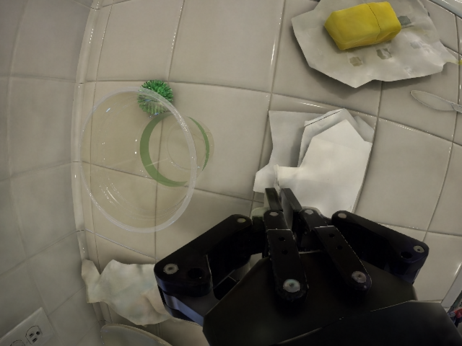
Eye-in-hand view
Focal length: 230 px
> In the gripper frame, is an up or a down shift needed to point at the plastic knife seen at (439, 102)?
It's up.
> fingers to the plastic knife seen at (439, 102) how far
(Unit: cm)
Looks like 21.6 centimeters.
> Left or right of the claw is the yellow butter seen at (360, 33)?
From what I can see, right.
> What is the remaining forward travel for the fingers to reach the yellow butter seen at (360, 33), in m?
Estimated 0.033 meters.
